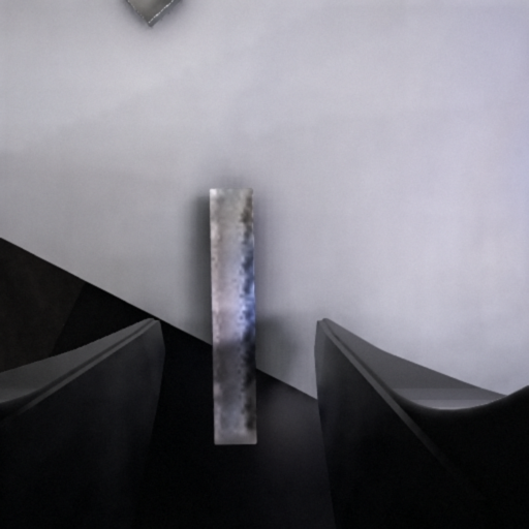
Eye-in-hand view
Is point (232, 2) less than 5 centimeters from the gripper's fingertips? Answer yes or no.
no

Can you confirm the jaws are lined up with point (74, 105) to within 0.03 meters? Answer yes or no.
no

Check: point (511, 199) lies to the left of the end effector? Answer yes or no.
no

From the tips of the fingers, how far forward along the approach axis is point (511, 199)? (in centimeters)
3.3 centimeters

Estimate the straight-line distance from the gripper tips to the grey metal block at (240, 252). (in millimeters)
18 millimeters

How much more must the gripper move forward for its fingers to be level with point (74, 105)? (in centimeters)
5.1 centimeters

